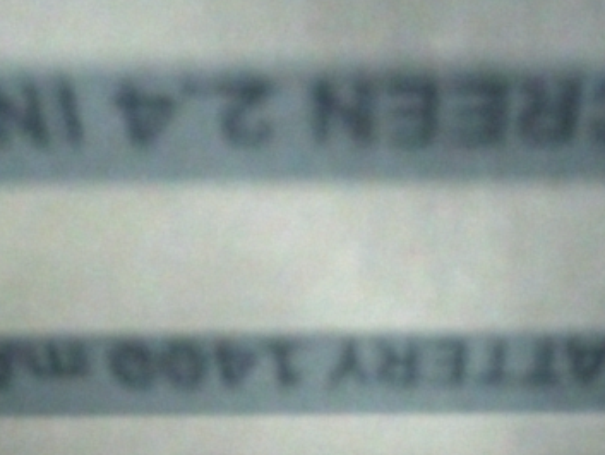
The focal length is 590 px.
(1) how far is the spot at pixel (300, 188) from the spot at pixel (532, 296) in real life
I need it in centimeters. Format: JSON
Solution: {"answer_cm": 1.0}
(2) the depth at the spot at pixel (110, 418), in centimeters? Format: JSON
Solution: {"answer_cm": 2.6}
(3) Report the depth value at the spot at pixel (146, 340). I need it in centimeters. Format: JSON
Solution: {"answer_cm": 2.4}
